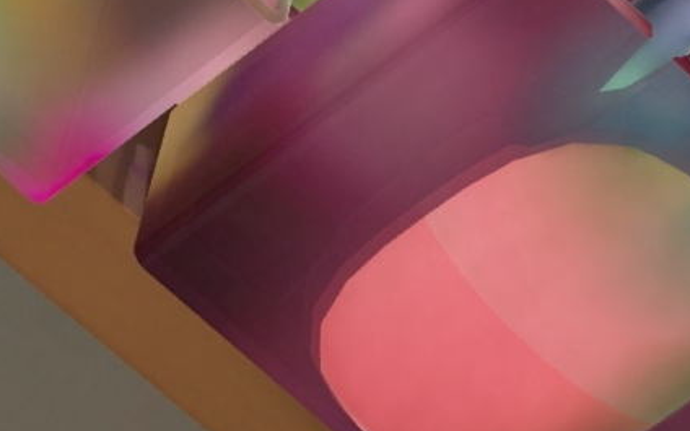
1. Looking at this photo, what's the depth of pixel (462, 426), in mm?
947mm.
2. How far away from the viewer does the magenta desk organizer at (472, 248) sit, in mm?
928mm.
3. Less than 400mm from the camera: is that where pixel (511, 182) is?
No.
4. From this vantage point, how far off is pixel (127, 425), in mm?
1094mm.
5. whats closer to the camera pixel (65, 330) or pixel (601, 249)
Pixel (601, 249).
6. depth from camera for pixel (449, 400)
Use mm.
944mm.
